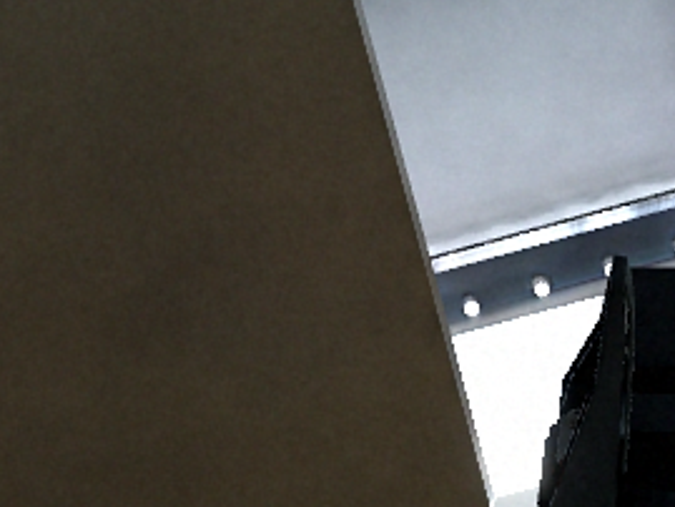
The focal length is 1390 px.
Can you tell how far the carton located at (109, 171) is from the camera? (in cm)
The camera is 33.1 cm from the carton located at (109, 171).
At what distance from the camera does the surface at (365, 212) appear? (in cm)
I'd estimate 32.2 cm.
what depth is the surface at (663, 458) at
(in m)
0.456 m, roughly.
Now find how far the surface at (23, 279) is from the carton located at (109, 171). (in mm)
~33 mm
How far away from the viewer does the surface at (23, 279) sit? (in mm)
Estimated at 329 mm.
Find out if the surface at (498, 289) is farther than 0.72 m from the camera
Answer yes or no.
yes
